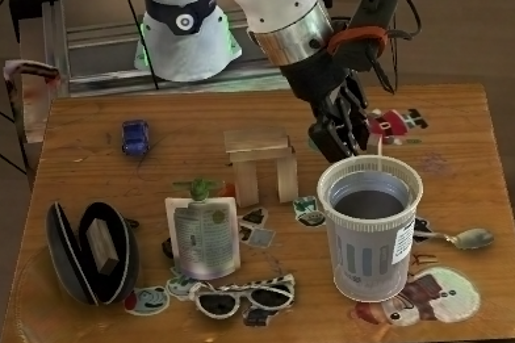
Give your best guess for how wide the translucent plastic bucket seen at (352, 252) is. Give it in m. approximately 0.10 meters
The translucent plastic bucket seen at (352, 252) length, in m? approximately 0.17 meters
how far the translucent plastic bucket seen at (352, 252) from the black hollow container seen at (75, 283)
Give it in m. approximately 0.31 meters
